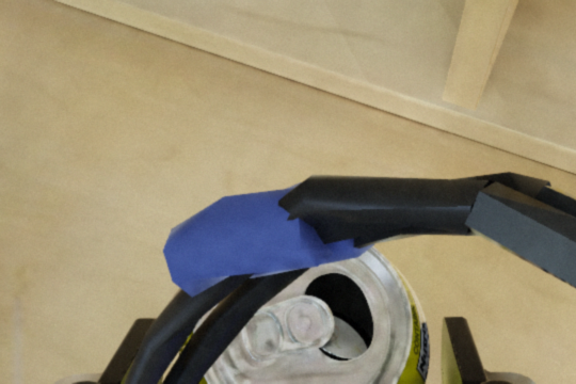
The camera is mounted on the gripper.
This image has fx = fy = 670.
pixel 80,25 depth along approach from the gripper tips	19 cm.
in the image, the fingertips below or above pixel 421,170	Below.
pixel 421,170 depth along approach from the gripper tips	13 cm.
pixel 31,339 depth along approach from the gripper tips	6 cm.
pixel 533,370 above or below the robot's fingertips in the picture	Below.
